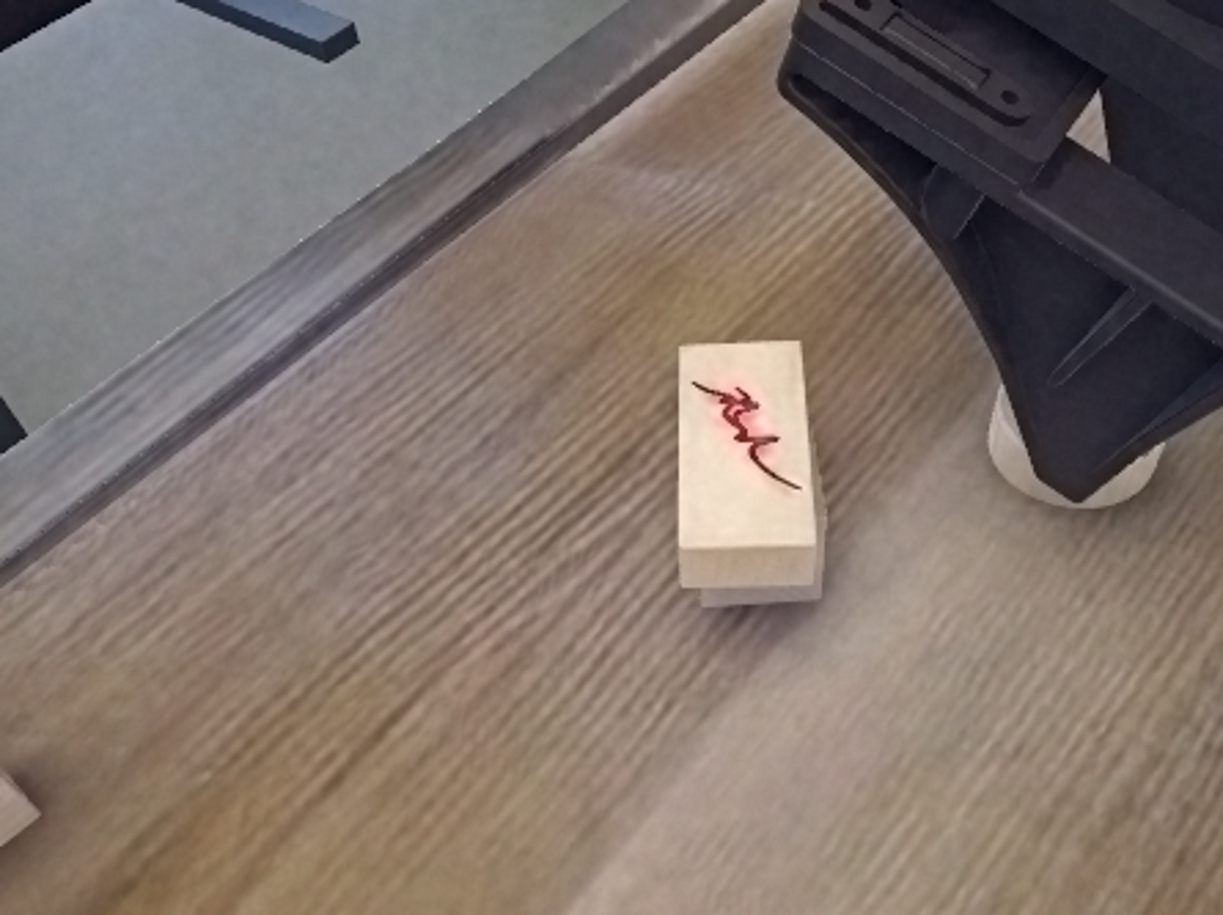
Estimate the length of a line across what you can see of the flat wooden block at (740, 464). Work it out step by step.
Real size ≈ 2.8 cm
Endpoints: (679, 464), (810, 464)
Size in pixels = 810 - 679 = 131 px
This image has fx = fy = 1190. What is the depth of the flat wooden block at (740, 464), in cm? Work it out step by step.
Distance = focal length × real size / size in pixels = 1190 × 2.8 / 131 = 25.4 cm
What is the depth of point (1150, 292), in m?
0.20
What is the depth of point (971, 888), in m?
0.24
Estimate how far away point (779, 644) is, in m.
0.28
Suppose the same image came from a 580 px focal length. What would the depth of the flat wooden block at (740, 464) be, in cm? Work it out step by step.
Distance = focal length × real size / size in pixels = 580 × 2.8 / 131 = 12.4 cm
